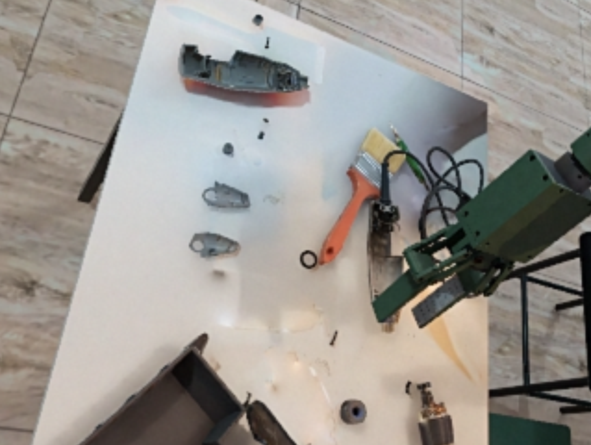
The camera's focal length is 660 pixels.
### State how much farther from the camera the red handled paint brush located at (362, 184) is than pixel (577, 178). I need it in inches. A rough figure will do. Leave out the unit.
12

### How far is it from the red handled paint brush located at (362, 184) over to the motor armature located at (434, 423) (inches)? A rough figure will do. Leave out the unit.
12

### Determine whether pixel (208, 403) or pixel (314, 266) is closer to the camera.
pixel (208, 403)

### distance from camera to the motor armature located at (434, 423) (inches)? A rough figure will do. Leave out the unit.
30

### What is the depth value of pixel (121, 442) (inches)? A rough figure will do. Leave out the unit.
25

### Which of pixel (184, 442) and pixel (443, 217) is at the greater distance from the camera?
pixel (443, 217)

